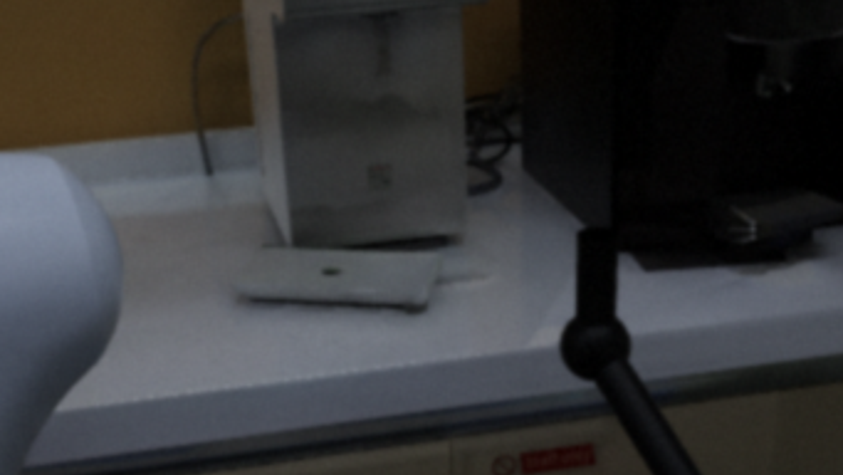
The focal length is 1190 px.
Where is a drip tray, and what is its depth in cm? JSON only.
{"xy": [302, 268], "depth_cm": 111.4}
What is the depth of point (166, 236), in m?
1.288
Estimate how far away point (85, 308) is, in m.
0.475
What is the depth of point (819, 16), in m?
1.082
